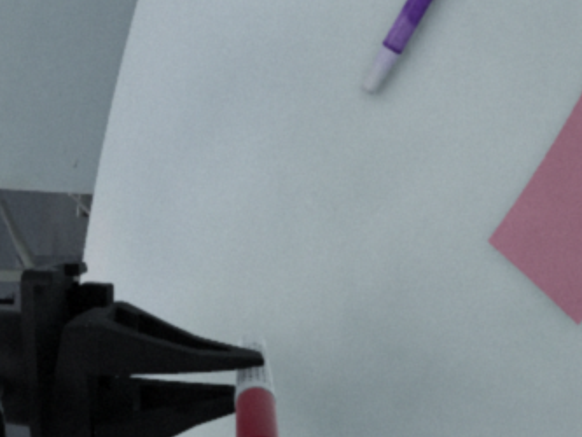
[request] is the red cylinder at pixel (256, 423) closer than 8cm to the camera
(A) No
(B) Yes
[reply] (A)
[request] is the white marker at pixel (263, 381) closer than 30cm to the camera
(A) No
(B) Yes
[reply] (B)
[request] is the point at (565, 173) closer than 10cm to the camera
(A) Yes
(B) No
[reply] (B)
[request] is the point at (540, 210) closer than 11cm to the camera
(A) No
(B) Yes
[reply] (A)
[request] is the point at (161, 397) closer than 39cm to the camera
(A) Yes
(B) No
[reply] (A)
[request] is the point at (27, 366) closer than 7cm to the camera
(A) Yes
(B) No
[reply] (B)
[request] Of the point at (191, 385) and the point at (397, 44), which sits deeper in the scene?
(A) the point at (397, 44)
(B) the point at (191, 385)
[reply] (A)
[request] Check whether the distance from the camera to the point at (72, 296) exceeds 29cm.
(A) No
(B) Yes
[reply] (A)
